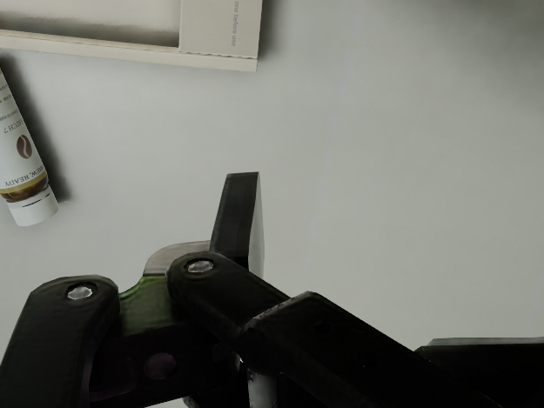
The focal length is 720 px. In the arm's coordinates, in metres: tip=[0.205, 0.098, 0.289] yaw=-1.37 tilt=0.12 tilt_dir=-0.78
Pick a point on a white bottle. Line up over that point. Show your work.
White bottle: pixel (10, 135)
Where the gripper would land: (331, 37)
Offset right in the picture: about -0.153 m
Offset up in the picture: about -0.034 m
Picture right, in the arm's axes = (cos(yaw), sin(yaw)) = (cos(-1.37), sin(-1.37)) = (0.199, -0.980)
Picture up, in the arm's axes = (-sin(yaw), cos(yaw)) = (0.980, 0.199)
Move = offset right * picture right + offset up * picture up = -0.153 * (0.199, -0.980) + (-0.034) * (0.980, 0.199) = (-0.064, 0.143) m
Target = tip + move = (0.205, 0.098) + (-0.064, 0.143) = (0.141, 0.241) m
Distance to move = sqrt((-0.064)^2 + 0.143^2) = 0.157 m
Lined up before moving (within 0.02 m)? 0.157 >= 0.02, so no
